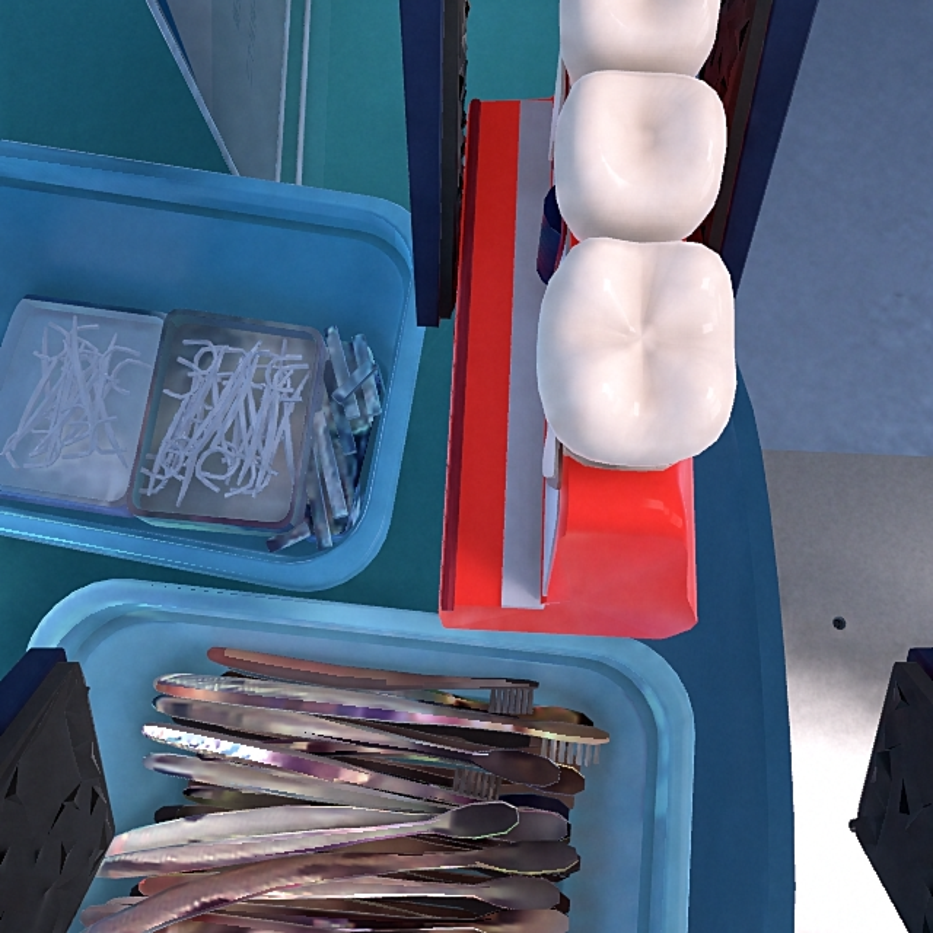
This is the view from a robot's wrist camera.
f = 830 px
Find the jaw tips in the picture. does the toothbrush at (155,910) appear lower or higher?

lower

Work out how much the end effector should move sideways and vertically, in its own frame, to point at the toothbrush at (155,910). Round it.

11 cm left; 20 cm down

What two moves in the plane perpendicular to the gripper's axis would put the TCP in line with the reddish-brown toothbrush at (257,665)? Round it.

9 cm left; 14 cm down

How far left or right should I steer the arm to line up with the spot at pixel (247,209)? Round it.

10 cm left

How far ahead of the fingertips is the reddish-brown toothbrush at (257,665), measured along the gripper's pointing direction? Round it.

~21 cm

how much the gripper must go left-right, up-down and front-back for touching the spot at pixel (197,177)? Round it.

11 cm left; 5 cm up; 29 cm forward

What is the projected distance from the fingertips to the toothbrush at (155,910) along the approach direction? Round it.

~14 cm

